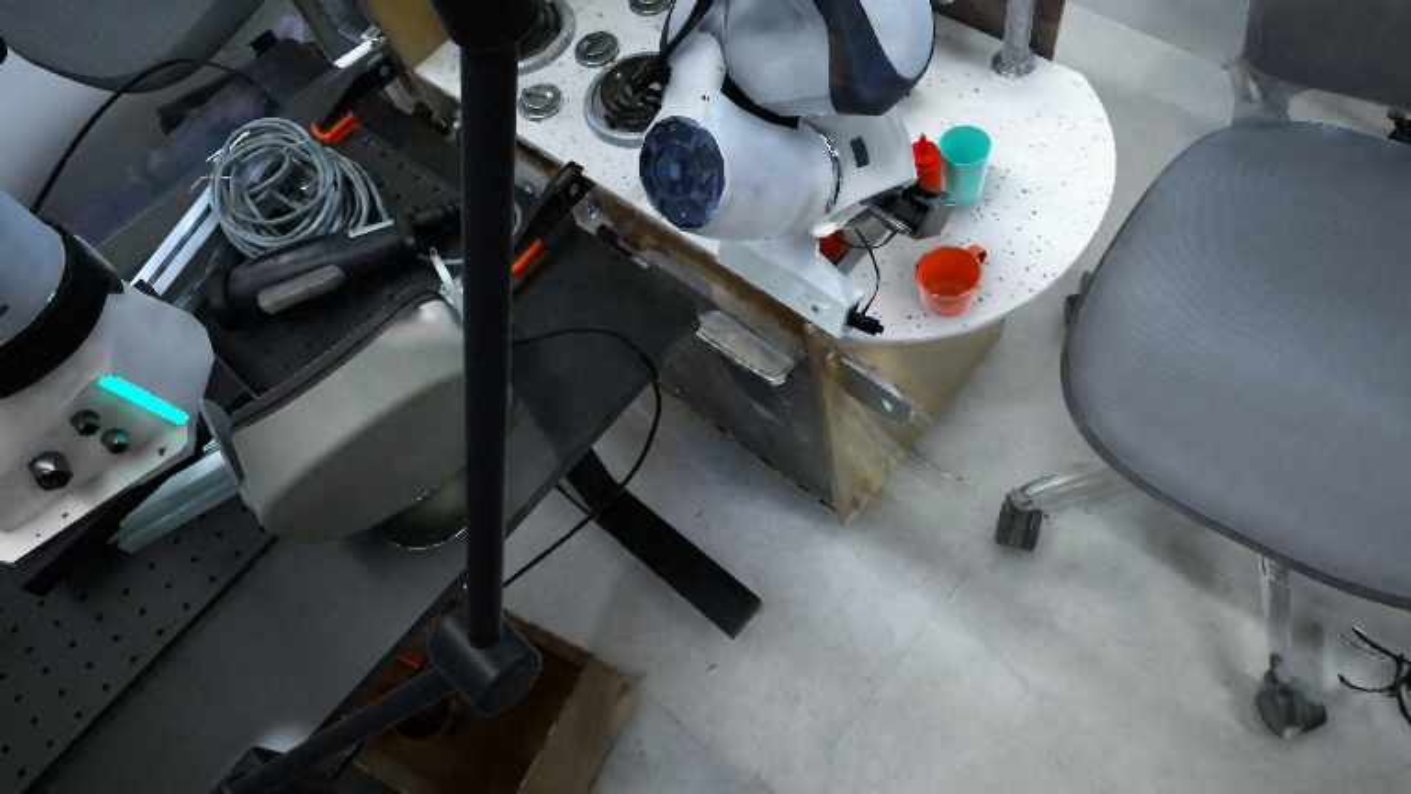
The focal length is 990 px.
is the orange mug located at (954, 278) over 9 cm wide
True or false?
False
